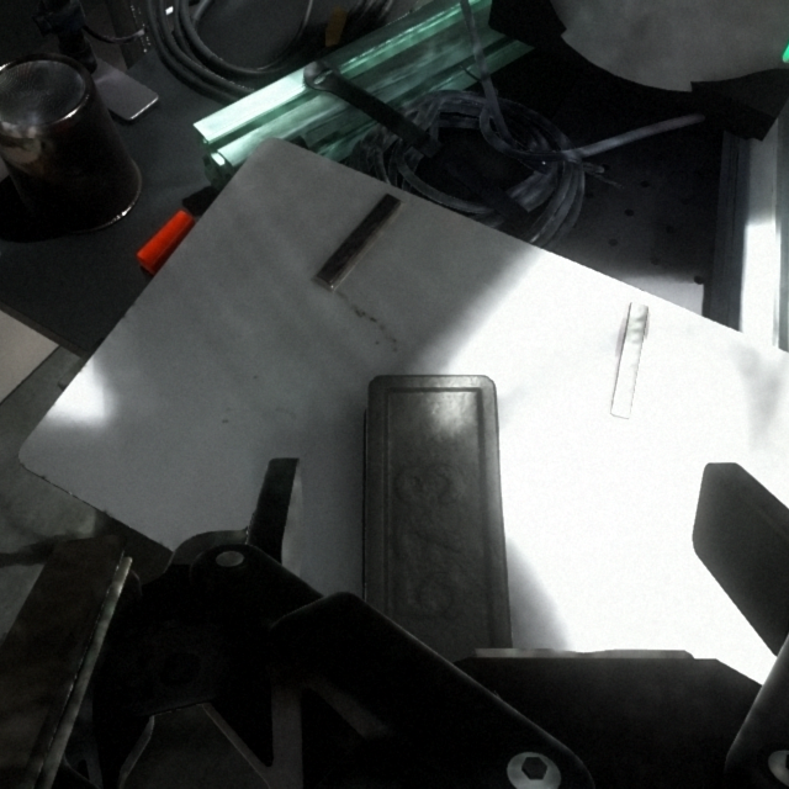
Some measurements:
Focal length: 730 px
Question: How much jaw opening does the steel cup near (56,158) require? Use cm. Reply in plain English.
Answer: Measured across, the steel cup near (56,158) comes to 6.0 centimeters.

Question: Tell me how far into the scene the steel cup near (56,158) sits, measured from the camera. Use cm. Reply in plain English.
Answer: The distance from the camera to the steel cup near (56,158) is 37.0 centimeters.

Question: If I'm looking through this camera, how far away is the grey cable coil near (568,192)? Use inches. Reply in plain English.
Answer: The distance from the camera to the grey cable coil near (568,192) is 15.8 inches.

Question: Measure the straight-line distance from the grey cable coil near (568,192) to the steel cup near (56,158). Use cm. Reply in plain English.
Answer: The direct distance between the grey cable coil near (568,192) and the steel cup near (56,158) works out to 27.0 centimeters.

